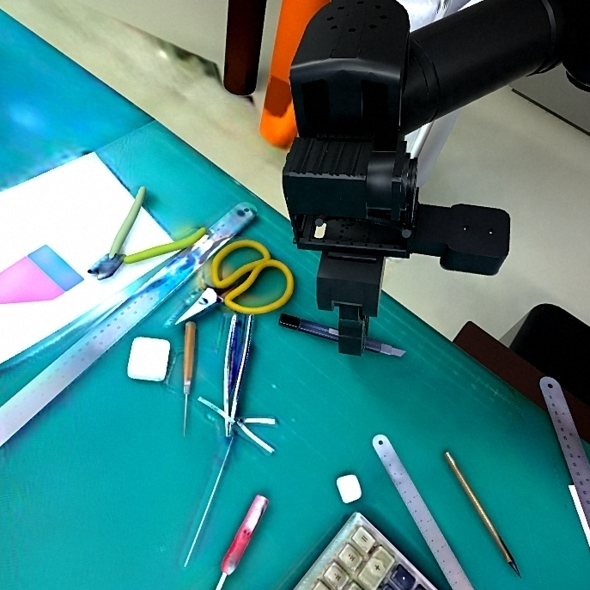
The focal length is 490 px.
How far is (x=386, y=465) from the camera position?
51.8 centimetres

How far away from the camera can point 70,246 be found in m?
0.603

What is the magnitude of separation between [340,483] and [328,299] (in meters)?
0.195

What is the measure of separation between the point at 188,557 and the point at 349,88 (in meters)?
0.414

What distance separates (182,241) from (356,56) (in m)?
0.357

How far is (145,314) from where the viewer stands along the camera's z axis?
568 mm

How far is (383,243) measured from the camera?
0.417m

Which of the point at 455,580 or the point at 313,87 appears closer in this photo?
the point at 313,87

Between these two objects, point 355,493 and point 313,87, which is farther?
point 355,493

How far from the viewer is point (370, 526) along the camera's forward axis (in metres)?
0.473

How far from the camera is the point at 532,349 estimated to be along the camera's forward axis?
1.234 meters

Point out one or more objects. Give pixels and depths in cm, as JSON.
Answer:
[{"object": "white rounded square block", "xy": [142, 363], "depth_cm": 52.4}, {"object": "short steel ruler", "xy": [415, 501], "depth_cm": 50.3}, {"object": "small red screwdriver", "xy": [251, 525], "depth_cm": 45.6}, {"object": "tweezers", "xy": [237, 362], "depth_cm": 55.3}, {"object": "black utility knife", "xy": [334, 333], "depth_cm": 58.6}, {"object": "long steel ruler", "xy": [161, 283], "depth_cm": 59.4}]

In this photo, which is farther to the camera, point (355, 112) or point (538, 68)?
point (538, 68)

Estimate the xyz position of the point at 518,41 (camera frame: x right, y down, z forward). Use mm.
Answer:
(185, -210, 406)

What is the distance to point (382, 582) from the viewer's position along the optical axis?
17.59 inches

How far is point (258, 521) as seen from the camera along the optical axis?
1.514ft

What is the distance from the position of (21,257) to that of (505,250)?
20.72 inches

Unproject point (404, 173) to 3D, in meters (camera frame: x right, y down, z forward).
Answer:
(0.076, -0.084, 0.337)
